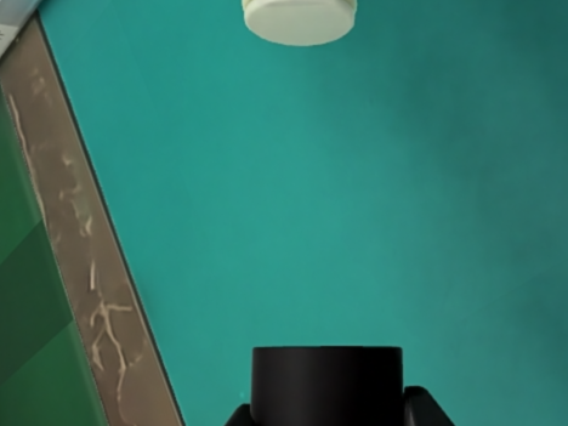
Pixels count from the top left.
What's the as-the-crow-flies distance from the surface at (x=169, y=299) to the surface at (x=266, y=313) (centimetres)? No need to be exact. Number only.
6
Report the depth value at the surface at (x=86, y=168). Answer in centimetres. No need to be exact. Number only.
35
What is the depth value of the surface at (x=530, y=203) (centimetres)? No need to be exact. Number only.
20
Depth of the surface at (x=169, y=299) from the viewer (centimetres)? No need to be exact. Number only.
31
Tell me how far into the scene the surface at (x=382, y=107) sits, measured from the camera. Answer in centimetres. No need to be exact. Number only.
23
